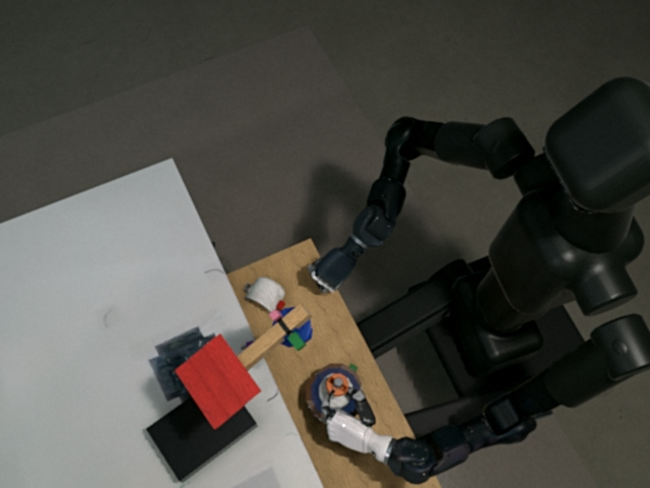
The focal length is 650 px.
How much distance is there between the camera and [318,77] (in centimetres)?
272.6

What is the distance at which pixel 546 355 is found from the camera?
5.920 ft

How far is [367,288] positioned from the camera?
2.348 metres

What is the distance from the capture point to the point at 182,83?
2688mm

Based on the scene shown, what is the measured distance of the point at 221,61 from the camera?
274.3cm

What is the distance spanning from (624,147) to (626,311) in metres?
1.702

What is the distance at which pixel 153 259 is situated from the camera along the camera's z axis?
61.02 inches

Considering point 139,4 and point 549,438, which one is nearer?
point 549,438

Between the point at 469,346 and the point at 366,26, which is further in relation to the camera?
the point at 366,26

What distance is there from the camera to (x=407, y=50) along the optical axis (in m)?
2.802

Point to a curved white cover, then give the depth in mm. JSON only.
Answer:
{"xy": [268, 296], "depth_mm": 1569}

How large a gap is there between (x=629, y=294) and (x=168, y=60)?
7.151 feet

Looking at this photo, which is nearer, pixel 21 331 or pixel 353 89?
pixel 21 331

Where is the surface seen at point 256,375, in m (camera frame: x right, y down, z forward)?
(-0.152, 0.291, 1.445)

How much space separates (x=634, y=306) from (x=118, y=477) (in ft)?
6.096

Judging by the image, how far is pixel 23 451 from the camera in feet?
4.470

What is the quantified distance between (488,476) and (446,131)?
4.109ft

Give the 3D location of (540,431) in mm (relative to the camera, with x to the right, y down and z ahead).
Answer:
(714, 620, 2161)
